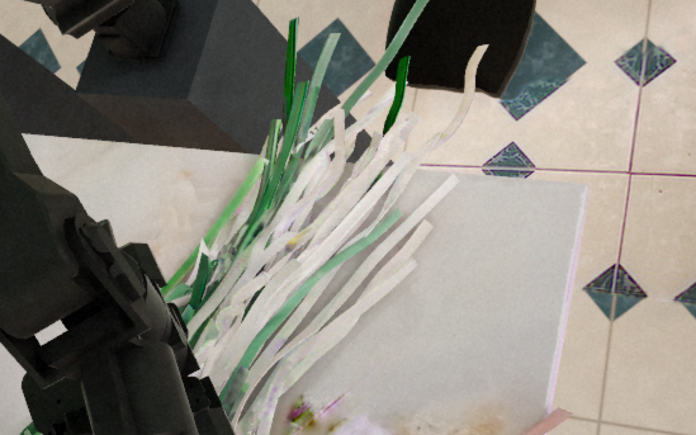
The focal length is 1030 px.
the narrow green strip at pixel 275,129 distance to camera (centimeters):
90
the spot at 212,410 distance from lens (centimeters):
68
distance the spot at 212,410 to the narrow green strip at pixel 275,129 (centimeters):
30
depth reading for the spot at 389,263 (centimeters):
82
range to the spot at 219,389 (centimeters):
82
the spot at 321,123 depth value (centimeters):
90
